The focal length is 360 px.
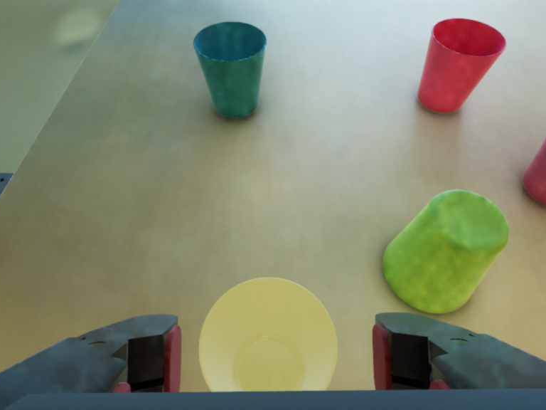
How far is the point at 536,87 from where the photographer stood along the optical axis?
46.4 cm

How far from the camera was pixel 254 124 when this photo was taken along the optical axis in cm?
42.0

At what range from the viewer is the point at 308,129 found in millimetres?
416

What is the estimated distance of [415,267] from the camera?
0.269 m

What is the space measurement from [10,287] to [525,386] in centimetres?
35.6

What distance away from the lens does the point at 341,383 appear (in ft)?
0.857

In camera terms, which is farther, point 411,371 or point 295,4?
point 295,4

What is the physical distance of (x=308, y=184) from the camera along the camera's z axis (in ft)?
1.210

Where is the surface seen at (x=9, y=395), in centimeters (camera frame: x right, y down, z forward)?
(-6.3, 4.6, 8.6)

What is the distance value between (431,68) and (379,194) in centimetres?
16.2

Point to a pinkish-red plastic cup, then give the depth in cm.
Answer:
[448, 72], 38.4 cm

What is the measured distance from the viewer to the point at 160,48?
51.1cm

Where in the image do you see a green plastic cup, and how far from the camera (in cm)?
[442,256], 24.4 cm

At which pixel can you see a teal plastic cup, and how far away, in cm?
(234, 84), 37.7 cm

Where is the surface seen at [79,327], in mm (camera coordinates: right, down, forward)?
(-152, 97, 283)

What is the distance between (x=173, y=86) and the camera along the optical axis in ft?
1.511

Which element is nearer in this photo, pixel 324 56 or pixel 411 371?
pixel 411 371

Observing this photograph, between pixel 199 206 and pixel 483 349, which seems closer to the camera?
pixel 483 349

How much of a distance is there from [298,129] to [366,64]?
0.534ft

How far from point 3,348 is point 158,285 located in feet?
0.395
